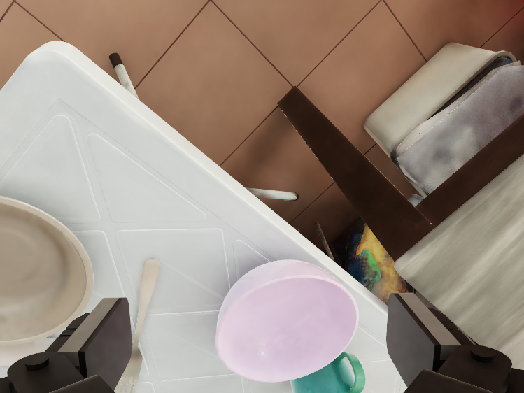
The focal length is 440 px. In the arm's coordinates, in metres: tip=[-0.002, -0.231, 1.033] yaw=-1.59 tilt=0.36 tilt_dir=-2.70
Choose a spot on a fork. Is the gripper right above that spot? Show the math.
Fork: pixel (147, 285)
Where the gripper would land: (179, 7)
Offset right in the image ≈ -0.073 m
Offset up in the image ≈ -0.190 m
Image right, in the arm's axes = (cos(yaw), sin(yaw)) = (cos(-1.59), sin(-1.59)) = (-0.019, -1.000)
Image up, in the arm's axes = (-sin(yaw), cos(yaw)) = (1.000, -0.019)
Move = offset right * image right + offset up * image up = -0.073 * (-0.019, -1.000) + (-0.190) * (1.000, -0.019) = (-0.189, 0.077) m
Goal = tip + move = (-0.002, -0.231) + (-0.189, 0.077) = (-0.191, -0.154) m
Length of the move = sqrt((-0.189)^2 + 0.077^2) = 0.204 m
Lined up (within 0.02 m)? 0.204 >= 0.02, so no
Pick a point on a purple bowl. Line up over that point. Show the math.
Purple bowl: pixel (261, 340)
Where the gripper would land: (179, 7)
Offset right in the image ≈ 0.045 m
Offset up in the image ≈ -0.277 m
Image right, in the arm's axes = (cos(yaw), sin(yaw)) = (cos(-1.59), sin(-1.59)) = (-0.019, -1.000)
Image up, in the arm's axes = (-sin(yaw), cos(yaw)) = (1.000, -0.019)
Move = offset right * image right + offset up * image up = 0.045 * (-0.019, -1.000) + (-0.277) * (1.000, -0.019) = (-0.278, -0.040) m
Goal = tip + move = (-0.002, -0.231) + (-0.278, -0.040) = (-0.280, -0.271) m
Length of the move = sqrt((-0.278)^2 + (-0.040)^2) = 0.281 m
Lined up before moving (within 0.02 m)? 0.281 >= 0.02, so no
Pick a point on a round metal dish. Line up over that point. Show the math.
Round metal dish: pixel (10, 287)
Where the gripper would land: (179, 7)
Offset right in the image ≈ -0.203 m
Offset up in the image ≈ -0.174 m
Image right, in the arm's axes = (cos(yaw), sin(yaw)) = (cos(-1.59), sin(-1.59)) = (-0.019, -1.000)
Image up, in the arm's axes = (-sin(yaw), cos(yaw)) = (1.000, -0.019)
Move = offset right * image right + offset up * image up = -0.203 * (-0.019, -1.000) + (-0.174) * (1.000, -0.019) = (-0.170, 0.206) m
Goal = tip + move = (-0.002, -0.231) + (-0.170, 0.206) = (-0.172, -0.025) m
Length of the move = sqrt((-0.170)^2 + 0.206^2) = 0.267 m
Lined up before moving (within 0.02 m)? 0.267 >= 0.02, so no
